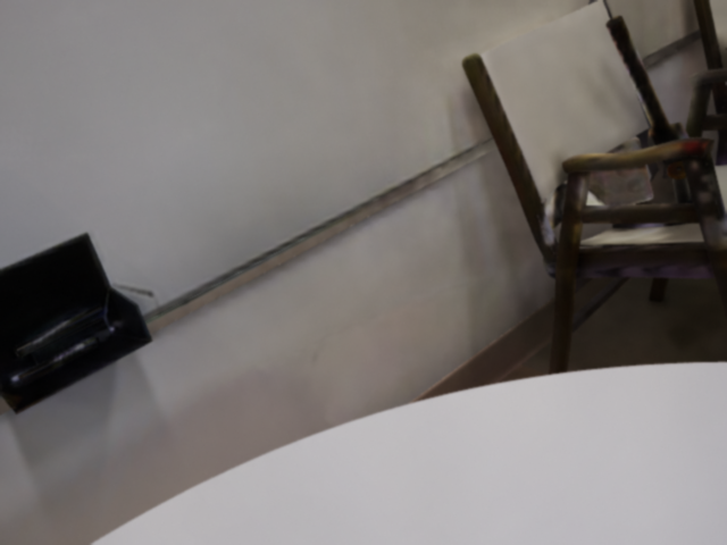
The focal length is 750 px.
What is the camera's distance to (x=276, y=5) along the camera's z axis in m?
1.229

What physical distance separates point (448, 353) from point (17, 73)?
1029 millimetres

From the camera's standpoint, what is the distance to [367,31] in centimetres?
135.1

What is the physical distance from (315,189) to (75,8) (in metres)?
0.489

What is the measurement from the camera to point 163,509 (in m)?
0.487

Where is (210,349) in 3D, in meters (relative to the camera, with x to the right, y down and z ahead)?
(-0.263, 0.132, 1.288)

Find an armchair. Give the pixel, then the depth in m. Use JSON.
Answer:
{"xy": [565, 106], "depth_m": 1.543}

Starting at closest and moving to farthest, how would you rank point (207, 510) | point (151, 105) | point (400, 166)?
1. point (207, 510)
2. point (151, 105)
3. point (400, 166)

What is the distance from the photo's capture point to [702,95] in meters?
1.602

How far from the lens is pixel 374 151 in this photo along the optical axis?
141.4 centimetres

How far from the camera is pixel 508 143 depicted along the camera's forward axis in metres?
1.409

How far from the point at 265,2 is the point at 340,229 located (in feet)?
1.364

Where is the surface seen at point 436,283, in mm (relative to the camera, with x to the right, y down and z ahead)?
(156, 23, 1600)

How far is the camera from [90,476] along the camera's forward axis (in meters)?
1.197

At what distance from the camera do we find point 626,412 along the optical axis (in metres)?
0.462

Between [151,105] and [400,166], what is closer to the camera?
[151,105]

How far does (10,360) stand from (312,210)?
0.554 metres

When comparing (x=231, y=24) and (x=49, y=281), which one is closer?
(x=49, y=281)
